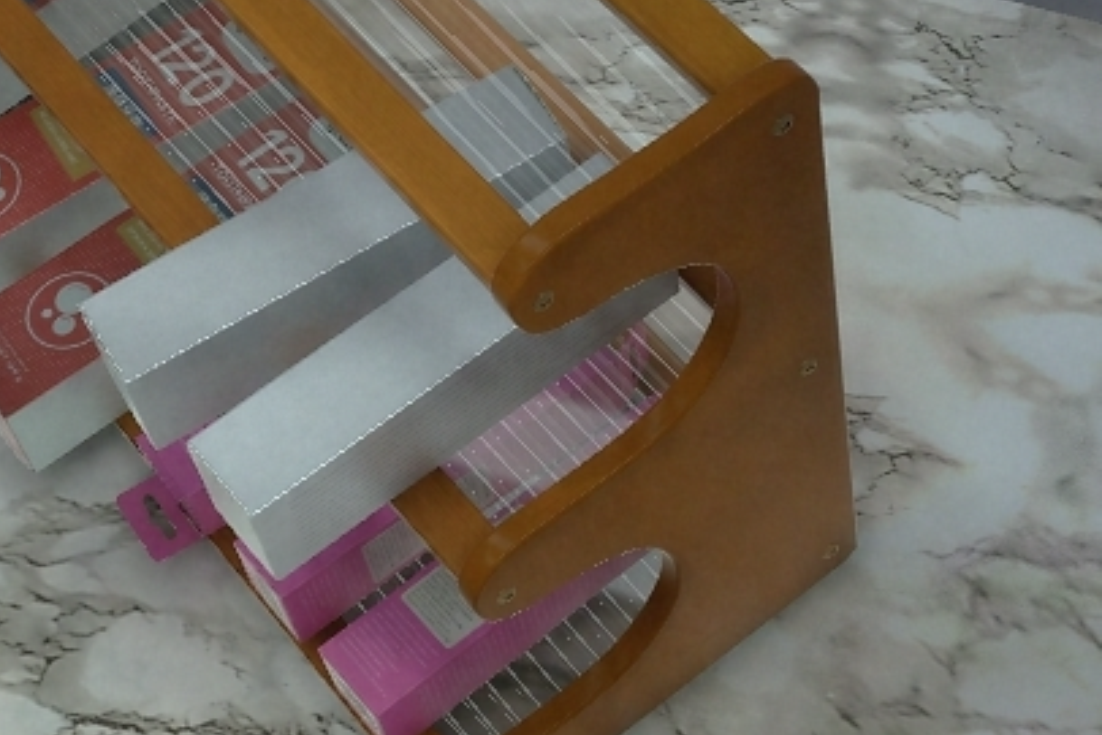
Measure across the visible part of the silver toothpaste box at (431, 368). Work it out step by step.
True span ≈ 5.5 cm
Endpoints: (385, 304), (480, 435)
Span in pixels = √((480 − 385)² + (435 − 304)²) = 162 px
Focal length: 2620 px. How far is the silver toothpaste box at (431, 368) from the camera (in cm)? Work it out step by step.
Depth = focal length × true span / span in pixels = 2620 × 5.5 / 162 = 89.0 cm
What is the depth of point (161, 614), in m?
1.041
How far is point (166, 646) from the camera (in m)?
1.034
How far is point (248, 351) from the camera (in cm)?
86.8
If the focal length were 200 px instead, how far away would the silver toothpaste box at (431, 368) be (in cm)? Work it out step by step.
Depth = focal length × true span / span in pixels = 200 × 5.5 / 162 = 6.8 cm
